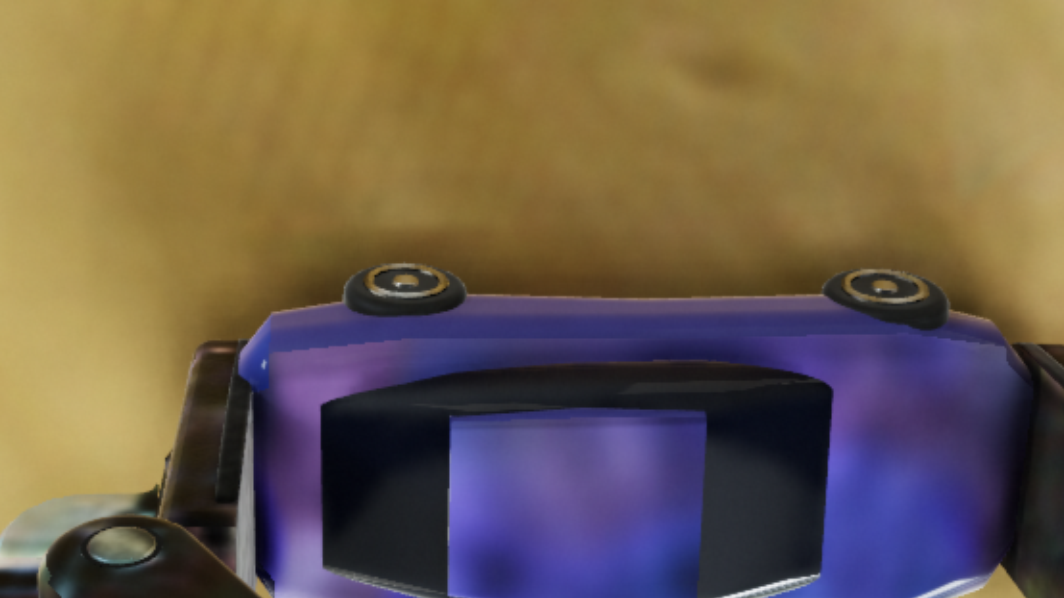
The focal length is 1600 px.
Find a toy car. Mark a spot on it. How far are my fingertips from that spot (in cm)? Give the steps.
Where the fingertips would meet: at (611, 394), depth ~ 17.0 cm
Toy car: at (532, 422), depth ~ 14.0 cm
Forward = object depth - fingertip depth = 14.0 - 17.0 = -3.0 cm
Right of the fingertips ~ -1.2 cm
Down from the fingertips ~ -0.4 cm
Total distance = sqrt(forward**2 + right**2 + down**2) = sqrt((-3.0)**2 + (-1.2)**2 + (-0.4)**2) = 3.3 cm
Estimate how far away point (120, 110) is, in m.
0.157
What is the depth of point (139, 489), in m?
0.168
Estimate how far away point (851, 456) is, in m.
0.148
